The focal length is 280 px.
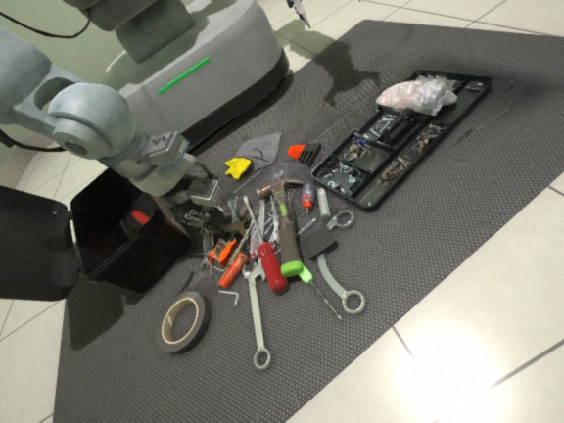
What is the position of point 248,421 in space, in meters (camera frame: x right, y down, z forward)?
(-0.043, 0.288, 0.389)

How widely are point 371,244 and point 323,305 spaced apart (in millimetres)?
126

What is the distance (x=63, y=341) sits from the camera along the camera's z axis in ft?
2.235

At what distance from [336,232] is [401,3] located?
877mm

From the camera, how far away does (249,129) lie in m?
0.857

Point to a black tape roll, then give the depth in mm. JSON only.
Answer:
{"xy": [200, 332], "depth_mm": 496}

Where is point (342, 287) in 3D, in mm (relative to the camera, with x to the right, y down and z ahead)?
(96, 117, 425)

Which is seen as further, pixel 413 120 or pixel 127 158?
pixel 413 120

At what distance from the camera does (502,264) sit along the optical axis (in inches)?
13.62

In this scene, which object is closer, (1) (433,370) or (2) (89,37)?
(1) (433,370)

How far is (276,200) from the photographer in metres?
0.575

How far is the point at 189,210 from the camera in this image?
1.732 ft

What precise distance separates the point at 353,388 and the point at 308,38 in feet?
3.728

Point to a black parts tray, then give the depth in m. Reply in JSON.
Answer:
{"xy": [363, 154], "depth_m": 0.571}

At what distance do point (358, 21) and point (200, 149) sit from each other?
707 millimetres

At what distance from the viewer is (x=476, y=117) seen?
0.493m

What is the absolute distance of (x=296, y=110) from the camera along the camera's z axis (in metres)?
0.799

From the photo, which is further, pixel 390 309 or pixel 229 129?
pixel 229 129

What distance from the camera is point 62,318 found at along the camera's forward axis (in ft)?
2.427
